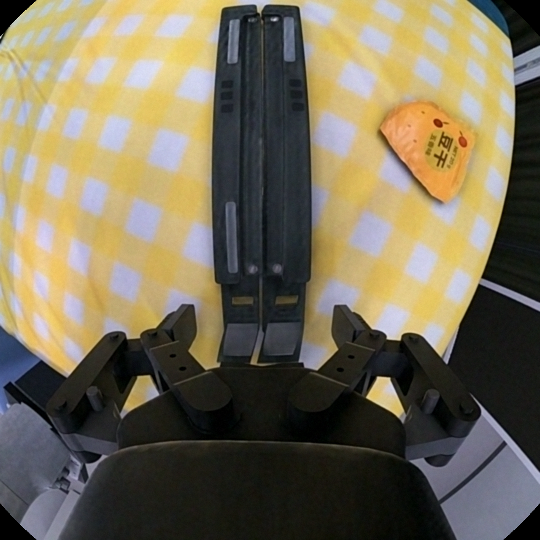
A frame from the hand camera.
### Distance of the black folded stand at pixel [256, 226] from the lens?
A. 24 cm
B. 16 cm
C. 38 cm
B. 16 cm

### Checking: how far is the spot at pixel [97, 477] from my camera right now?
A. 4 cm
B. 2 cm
B. 2 cm

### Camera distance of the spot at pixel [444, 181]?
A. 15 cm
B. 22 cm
A. 15 cm

